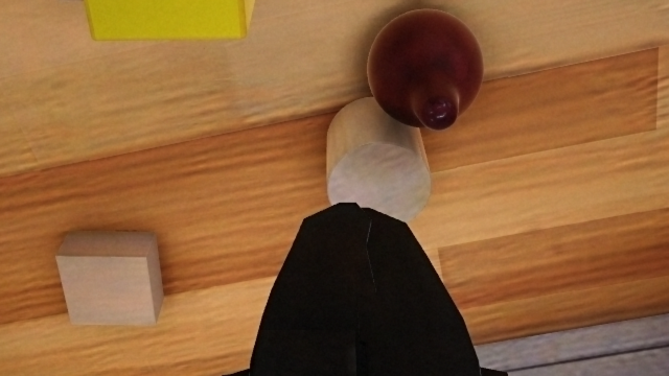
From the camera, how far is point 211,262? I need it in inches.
Maybe 9.6 in.
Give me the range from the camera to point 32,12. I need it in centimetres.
Around 19.7 cm.
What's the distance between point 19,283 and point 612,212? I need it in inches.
It's about 8.2 in.
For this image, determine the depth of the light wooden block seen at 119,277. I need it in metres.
The camera is 0.228 m from the light wooden block seen at 119,277.
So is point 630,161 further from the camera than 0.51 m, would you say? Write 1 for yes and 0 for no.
0
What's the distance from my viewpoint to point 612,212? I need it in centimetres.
Roughly 23.5 cm from the viewpoint.
